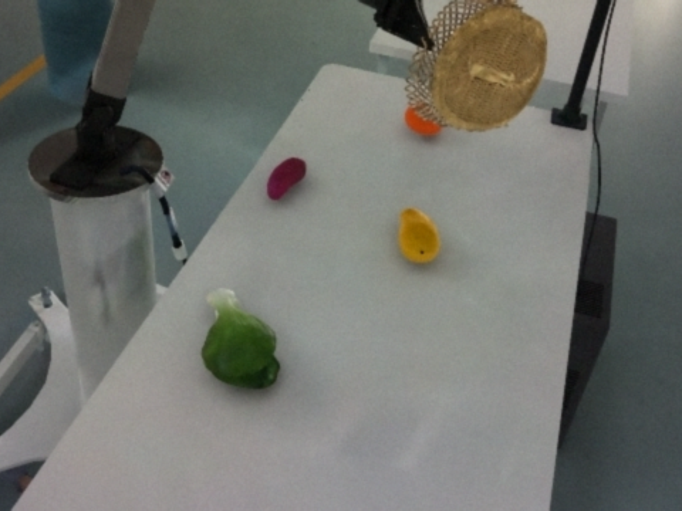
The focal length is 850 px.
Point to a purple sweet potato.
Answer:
(293,169)

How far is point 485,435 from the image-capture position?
1131mm

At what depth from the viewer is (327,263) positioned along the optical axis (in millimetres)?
1373

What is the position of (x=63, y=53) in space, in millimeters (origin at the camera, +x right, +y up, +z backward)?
(-970, 707, -2971)

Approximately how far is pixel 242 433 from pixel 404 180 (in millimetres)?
647

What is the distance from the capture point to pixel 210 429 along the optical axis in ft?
3.605

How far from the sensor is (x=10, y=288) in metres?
2.334

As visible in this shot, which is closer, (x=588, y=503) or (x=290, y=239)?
(x=290, y=239)

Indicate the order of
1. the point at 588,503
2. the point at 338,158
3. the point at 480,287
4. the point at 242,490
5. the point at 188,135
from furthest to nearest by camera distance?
1. the point at 188,135
2. the point at 588,503
3. the point at 338,158
4. the point at 480,287
5. the point at 242,490

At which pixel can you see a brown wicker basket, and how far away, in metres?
(509, 61), 1.476 metres

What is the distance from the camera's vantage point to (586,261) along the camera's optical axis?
1965mm

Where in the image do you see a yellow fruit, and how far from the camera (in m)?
(421, 244), 1.354 m

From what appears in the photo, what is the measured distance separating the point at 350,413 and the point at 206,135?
2.037 meters

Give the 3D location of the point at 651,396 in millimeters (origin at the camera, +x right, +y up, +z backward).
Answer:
(813, -370, -2231)

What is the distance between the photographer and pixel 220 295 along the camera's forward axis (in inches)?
48.46

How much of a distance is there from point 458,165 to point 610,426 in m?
0.912

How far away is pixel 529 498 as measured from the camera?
41.70 inches

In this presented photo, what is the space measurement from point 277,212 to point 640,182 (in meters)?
1.952

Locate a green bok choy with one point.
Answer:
(232, 359)

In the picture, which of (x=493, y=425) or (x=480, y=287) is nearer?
(x=493, y=425)

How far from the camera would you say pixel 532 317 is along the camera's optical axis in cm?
131.6
